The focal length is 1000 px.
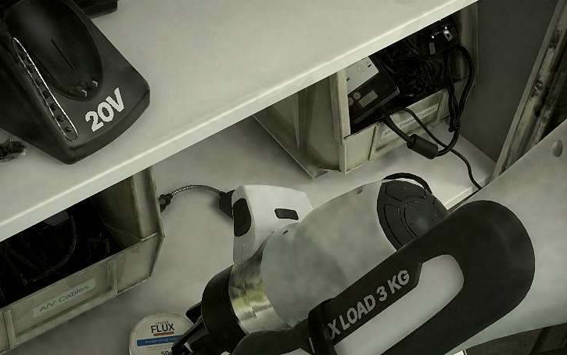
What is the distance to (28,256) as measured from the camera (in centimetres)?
92.7

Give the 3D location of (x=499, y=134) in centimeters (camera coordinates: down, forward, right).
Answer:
(-4.9, 113.9, 24.7)

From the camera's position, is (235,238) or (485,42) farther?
(485,42)

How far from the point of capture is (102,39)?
2.183 ft

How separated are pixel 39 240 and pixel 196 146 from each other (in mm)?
255

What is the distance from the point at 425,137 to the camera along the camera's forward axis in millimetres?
1179

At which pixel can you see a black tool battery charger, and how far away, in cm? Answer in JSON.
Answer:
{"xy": [57, 84], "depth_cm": 65.1}

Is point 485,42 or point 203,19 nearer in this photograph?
point 203,19

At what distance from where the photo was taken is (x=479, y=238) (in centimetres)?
50.8

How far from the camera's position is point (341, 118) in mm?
1007

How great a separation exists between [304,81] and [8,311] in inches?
12.65

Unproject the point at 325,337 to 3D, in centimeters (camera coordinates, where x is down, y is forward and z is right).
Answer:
(9.1, 56.4, 2.4)

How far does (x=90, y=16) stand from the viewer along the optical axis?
0.75 m

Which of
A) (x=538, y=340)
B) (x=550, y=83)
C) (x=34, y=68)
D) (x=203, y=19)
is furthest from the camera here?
(x=538, y=340)

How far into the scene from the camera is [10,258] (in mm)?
918

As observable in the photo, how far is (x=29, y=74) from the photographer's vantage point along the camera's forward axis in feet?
2.05

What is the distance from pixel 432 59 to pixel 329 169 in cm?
18.7

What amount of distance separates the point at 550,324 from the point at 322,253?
0.19 metres
